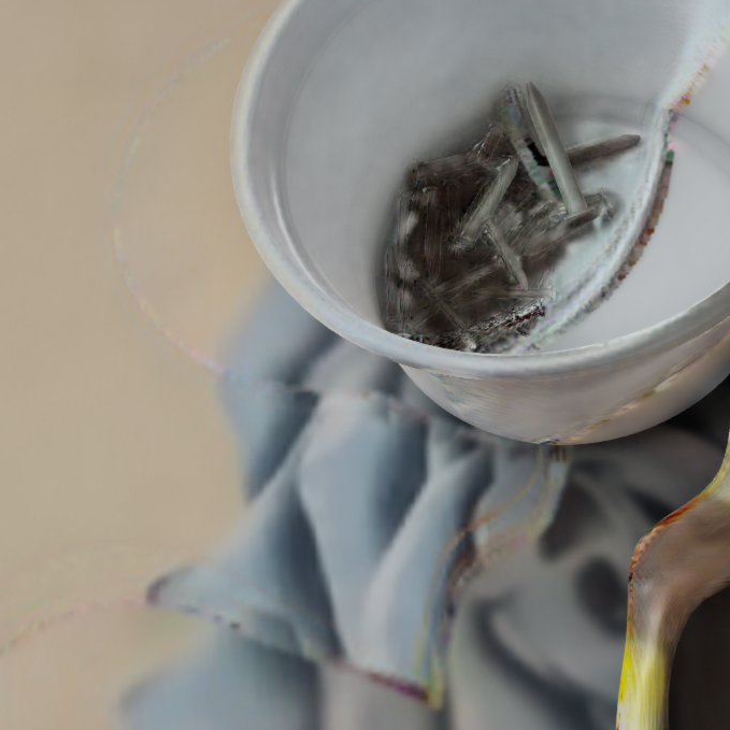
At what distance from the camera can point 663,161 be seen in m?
0.32

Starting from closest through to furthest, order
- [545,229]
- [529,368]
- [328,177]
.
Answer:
[529,368], [328,177], [545,229]

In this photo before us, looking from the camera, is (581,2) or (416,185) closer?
(581,2)

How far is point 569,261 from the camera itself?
313mm

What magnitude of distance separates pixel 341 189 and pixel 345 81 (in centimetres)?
2.5

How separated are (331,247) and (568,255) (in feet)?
0.21

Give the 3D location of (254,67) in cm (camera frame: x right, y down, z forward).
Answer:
(-2.3, -6.2, 26.6)

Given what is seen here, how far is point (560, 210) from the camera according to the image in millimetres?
313

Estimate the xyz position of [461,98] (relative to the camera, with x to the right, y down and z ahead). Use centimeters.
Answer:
(2.4, -6.7, 32.0)

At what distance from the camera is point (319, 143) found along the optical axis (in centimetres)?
28.6

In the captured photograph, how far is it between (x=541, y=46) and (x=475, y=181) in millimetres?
37

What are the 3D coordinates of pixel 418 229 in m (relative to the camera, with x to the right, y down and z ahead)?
(0.013, -0.034, 0.321)

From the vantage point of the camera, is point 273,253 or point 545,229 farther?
point 545,229

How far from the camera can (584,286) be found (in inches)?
12.19

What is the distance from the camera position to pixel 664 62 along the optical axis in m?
0.30

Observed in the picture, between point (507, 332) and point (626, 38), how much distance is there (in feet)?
0.25

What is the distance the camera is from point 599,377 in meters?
0.25

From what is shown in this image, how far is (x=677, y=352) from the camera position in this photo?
0.25 meters

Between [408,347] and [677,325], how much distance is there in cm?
4.8

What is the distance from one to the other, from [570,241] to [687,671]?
0.366 feet

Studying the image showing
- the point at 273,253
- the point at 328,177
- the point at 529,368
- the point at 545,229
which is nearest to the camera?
the point at 529,368

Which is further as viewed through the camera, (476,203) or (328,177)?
(476,203)

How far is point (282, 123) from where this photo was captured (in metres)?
0.27
